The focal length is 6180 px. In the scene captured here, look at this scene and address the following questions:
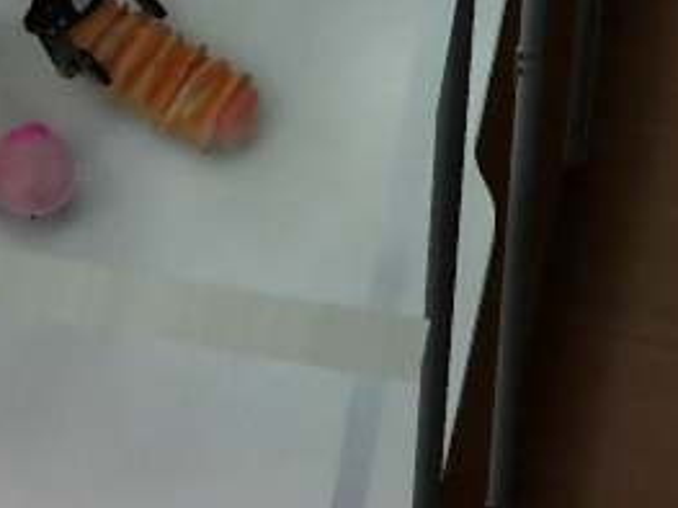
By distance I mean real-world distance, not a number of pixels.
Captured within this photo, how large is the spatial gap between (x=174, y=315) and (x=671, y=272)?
97.35 inches

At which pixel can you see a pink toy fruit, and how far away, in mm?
(21, 163), 4161 mm

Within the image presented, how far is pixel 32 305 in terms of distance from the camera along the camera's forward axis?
2.570 meters

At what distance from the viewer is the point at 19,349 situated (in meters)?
4.158

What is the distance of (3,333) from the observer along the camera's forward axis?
416.4cm

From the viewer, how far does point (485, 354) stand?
4.979m

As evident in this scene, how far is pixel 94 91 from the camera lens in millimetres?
4249

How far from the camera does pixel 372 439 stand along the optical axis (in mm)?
2966

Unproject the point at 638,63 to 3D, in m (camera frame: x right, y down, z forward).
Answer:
(0.247, -0.157, 5.106)

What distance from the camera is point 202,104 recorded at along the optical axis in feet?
13.820

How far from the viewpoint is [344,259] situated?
13.748ft

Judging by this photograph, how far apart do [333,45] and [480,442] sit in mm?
747

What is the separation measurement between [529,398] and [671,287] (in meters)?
0.153

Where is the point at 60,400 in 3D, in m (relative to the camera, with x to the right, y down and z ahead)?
(-0.187, 0.099, 4.141)
